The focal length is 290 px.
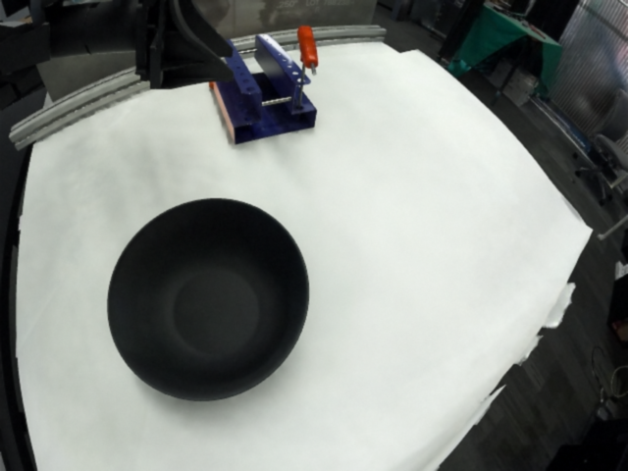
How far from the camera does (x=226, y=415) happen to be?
21.2 cm

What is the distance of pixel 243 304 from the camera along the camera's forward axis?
0.902 feet

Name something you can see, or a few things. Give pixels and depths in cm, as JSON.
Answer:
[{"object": "black bowl", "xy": [177, 310], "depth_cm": 26.2}, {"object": "blue holder", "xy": [259, 117], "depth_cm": 37.0}]

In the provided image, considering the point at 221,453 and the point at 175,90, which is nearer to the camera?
the point at 221,453

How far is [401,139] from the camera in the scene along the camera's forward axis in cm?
43.7

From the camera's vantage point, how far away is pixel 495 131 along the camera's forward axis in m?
0.498

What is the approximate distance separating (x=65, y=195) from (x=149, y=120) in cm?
18.0

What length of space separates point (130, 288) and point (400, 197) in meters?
0.331

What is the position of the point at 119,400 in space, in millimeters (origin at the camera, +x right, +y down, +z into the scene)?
(-185, 157, 206)

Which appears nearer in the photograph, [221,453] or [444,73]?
[221,453]

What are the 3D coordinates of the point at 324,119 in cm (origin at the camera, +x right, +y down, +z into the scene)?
(1.6, -18.2, 43.7)

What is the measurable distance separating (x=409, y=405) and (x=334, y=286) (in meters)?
0.142

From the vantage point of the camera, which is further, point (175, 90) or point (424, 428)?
point (175, 90)

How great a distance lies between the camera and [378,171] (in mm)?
393

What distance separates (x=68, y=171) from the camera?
1.093ft

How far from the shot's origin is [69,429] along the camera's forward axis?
166 millimetres

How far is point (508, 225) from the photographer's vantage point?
379 millimetres

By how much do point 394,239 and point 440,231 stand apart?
6.9 cm
